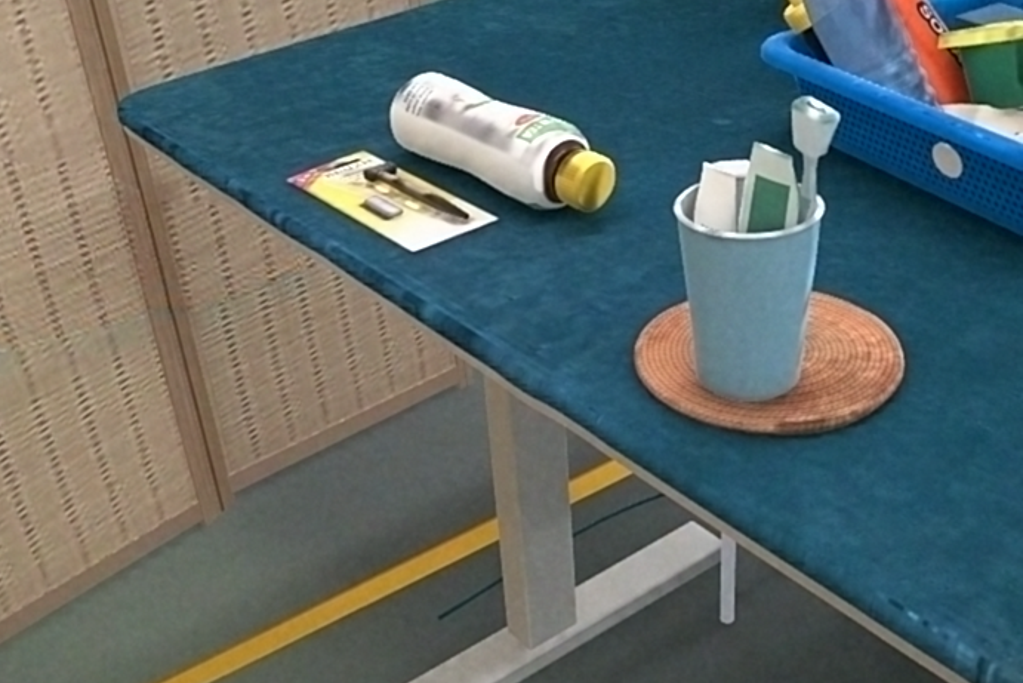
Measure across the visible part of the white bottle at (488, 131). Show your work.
True size ≈ 5.7 cm
Opposite edges: (471, 173), (500, 103)
Apparent size = √((500 - 471)² + (173 - 103)²) = 76 px
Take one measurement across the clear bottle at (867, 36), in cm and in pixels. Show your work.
True size ≈ 5.5 cm
Opposite edges: (829, 56), (901, 20)
Apparent size = √((901 - 829)² + (56 - 20)²) = 80 px
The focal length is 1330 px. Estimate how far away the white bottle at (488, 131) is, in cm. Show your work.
Depth = focal length × true size / apparent size = 1330 × 5.7 / 76 = 99.8 cm
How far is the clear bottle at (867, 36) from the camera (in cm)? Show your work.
Depth = focal length × true size / apparent size = 1330 × 5.5 / 80 = 91.4 cm
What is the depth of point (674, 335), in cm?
82.2
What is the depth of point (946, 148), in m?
0.91
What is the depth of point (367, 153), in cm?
112.6
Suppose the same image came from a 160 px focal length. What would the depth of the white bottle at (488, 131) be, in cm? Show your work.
Depth = focal length × true size / apparent size = 160 × 5.7 / 76 = 12.0 cm
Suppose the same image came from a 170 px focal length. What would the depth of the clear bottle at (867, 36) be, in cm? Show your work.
Depth = focal length × true size / apparent size = 170 × 5.5 / 80 = 11.7 cm
